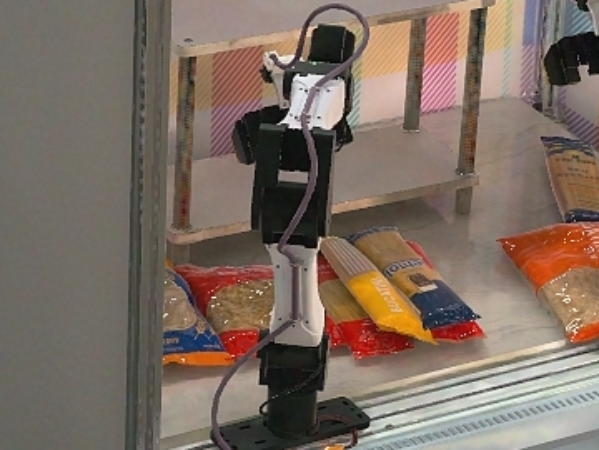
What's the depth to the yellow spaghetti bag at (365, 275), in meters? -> About 4.00 metres from the camera.
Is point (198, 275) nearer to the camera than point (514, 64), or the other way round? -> I'd say point (198, 275).
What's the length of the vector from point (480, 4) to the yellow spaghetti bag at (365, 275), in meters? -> Around 0.44 metres, point to point.
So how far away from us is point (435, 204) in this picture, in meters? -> I'd estimate 4.33 metres.
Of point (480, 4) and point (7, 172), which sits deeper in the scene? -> That's point (480, 4).
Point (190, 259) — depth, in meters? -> Depth: 4.14 metres.
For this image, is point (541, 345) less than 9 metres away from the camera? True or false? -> true
